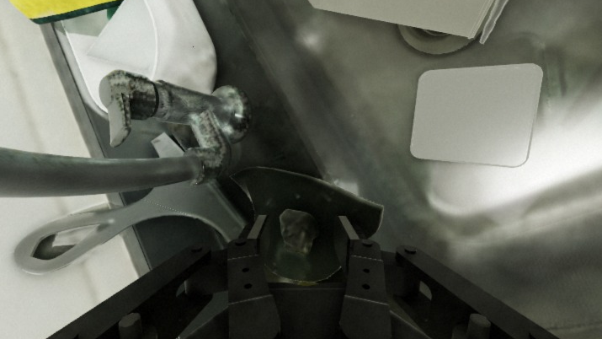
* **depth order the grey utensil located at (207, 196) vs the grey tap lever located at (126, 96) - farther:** the grey utensil
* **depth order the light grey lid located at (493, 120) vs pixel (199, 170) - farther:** the light grey lid located at (493, 120)
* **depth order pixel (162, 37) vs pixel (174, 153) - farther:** pixel (174, 153)
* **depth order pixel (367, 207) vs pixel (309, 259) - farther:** pixel (309, 259)
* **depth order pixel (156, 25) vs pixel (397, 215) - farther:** pixel (397, 215)
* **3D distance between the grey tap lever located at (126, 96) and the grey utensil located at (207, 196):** 10.9 cm
